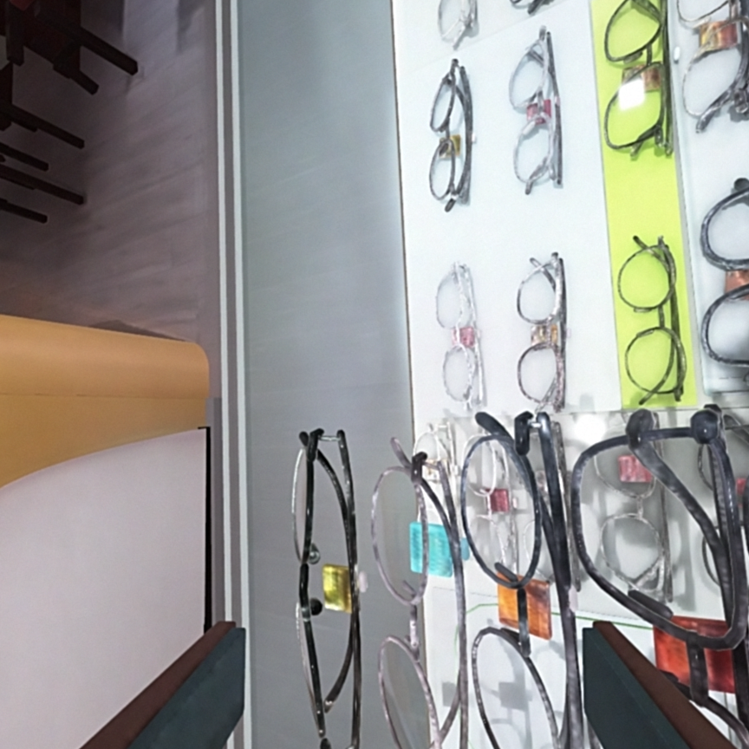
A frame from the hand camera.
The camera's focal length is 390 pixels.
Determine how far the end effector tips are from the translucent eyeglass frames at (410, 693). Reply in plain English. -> Roughly 7.5 cm.
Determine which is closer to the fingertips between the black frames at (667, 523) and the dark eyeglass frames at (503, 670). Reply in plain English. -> The answer is the dark eyeglass frames.
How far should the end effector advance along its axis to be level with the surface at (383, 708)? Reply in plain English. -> I'd say 8.0 cm.
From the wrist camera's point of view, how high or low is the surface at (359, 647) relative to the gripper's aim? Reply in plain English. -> Estimate: 5.0 cm down.
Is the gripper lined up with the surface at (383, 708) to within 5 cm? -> No.
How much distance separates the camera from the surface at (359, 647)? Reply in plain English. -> 18.0 cm from the camera.
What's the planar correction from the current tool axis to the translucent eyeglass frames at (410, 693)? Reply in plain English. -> The gripper should go 0.3 cm left and 5.3 cm down.
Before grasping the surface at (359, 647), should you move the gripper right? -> No.
